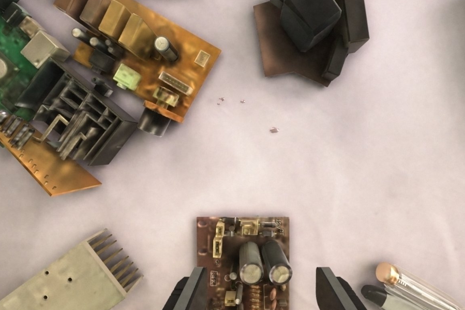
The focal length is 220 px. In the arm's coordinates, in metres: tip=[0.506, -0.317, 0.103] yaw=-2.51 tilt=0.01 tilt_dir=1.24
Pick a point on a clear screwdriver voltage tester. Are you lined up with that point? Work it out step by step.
Clear screwdriver voltage tester: pixel (449, 309)
Spot straight below the gripper: (259, 242)
Error right in the image ~ 0.145 m
Error up in the image ~ -0.044 m
Image right, in the arm's axes = (cos(yaw), sin(yaw)) = (cos(-2.51), sin(-2.51)) = (-0.807, -0.590)
Image up, in the arm's axes = (-sin(yaw), cos(yaw)) = (0.590, -0.807)
Move = error right * image right + error up * image up = 0.145 * (-0.807, -0.590) + (-0.044) * (0.590, -0.807) = (-0.143, -0.050) m
Goal = tip + move = (0.506, -0.317) + (-0.143, -0.050) = (0.363, -0.367) m
Distance to move = sqrt((-0.143)**2 + (-0.050)**2) = 0.151 m
Lined up (within 0.02 m)? 0.151 >= 0.02, so no
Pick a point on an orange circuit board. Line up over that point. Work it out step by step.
Orange circuit board: pixel (161, 49)
Spot straight below the gripper: (259, 242)
Error right in the image ~ -0.071 m
Error up in the image ~ 0.150 m
Image right, in the arm's axes = (cos(yaw), sin(yaw)) = (cos(-2.51), sin(-2.51)) = (-0.807, -0.590)
Image up, in the arm's axes = (-sin(yaw), cos(yaw)) = (0.590, -0.807)
Move = error right * image right + error up * image up = -0.071 * (-0.807, -0.590) + 0.150 * (0.590, -0.807) = (0.146, -0.079) m
Goal = tip + move = (0.506, -0.317) + (0.146, -0.079) = (0.652, -0.396) m
Distance to move = sqrt(0.146**2 + (-0.079)**2) = 0.166 m
Already lined up (within 0.02 m)? 0.166 >= 0.02, so no
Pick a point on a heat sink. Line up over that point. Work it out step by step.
Heat sink: pixel (80, 288)
Spot straight below the gripper: (259, 242)
Error right in the image ~ -0.131 m
Error up in the image ~ -0.023 m
Image right, in the arm's axes = (cos(yaw), sin(yaw)) = (cos(-2.51), sin(-2.51)) = (-0.807, -0.590)
Image up, in the arm's axes = (-sin(yaw), cos(yaw)) = (0.590, -0.807)
Move = error right * image right + error up * image up = -0.131 * (-0.807, -0.590) + (-0.023) * (0.590, -0.807) = (0.092, 0.096) m
Goal = tip + move = (0.506, -0.317) + (0.092, 0.096) = (0.598, -0.221) m
Distance to move = sqrt(0.092**2 + 0.096**2) = 0.133 m
Already lined up (within 0.02 m)? 0.133 >= 0.02, so no
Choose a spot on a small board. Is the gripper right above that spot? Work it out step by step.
Small board: pixel (310, 11)
Spot straight below the gripper: (259, 242)
Error right in the image ~ 0.032 m
Error up in the image ~ 0.170 m
Image right, in the arm's axes = (cos(yaw), sin(yaw)) = (cos(-2.51), sin(-2.51)) = (-0.807, -0.590)
Image up, in the arm's axes = (-sin(yaw), cos(yaw)) = (0.590, -0.807)
Move = error right * image right + error up * image up = 0.032 * (-0.807, -0.590) + 0.170 * (0.590, -0.807) = (0.074, -0.156) m
Goal = tip + move = (0.506, -0.317) + (0.074, -0.156) = (0.580, -0.473) m
Distance to move = sqrt(0.074**2 + (-0.156)**2) = 0.173 m
Lined up (within 0.02 m)? 0.173 >= 0.02, so no
